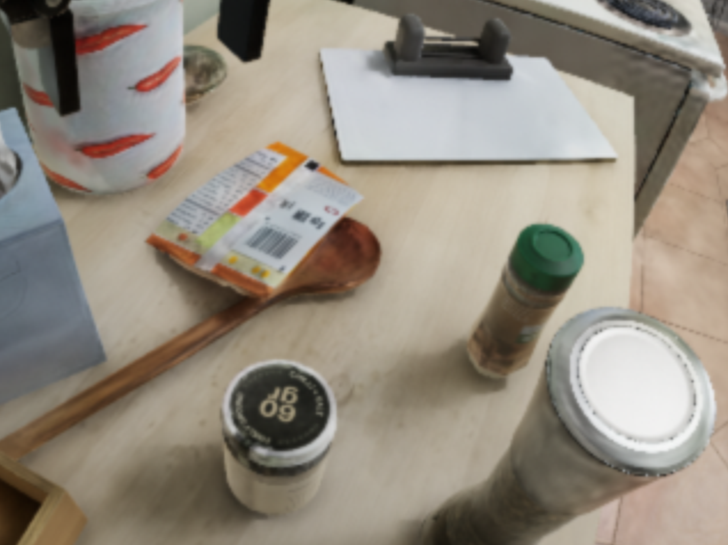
farther object (the pepper grinder seen at column 500, row 534 | the small jar seen at column 294, row 493)	small jar
farther object (the spice bottle seen at column 507, row 351 | the brown wooden spoon seen at column 328, row 273)	brown wooden spoon
farther object (the spot at pixel column 365, row 287 | the blue tissue box seen at column 19, row 312)	spot at pixel column 365, row 287
farther object (the spot at pixel column 445, row 413 | the spot at pixel column 612, row 422)	spot at pixel column 445, row 413
farther object (the spot at pixel column 639, row 424 | the spot at pixel column 53, row 344)	spot at pixel column 53, row 344
the spot at pixel column 355, row 397 distance from viewpoint (centimetres)	38.5
the spot at pixel column 282, row 204 depth estimate (centimetres)	43.5
est. distance the blue tissue box seen at column 19, row 312 to the small jar seen at column 294, row 493 (centimetres)	17.1
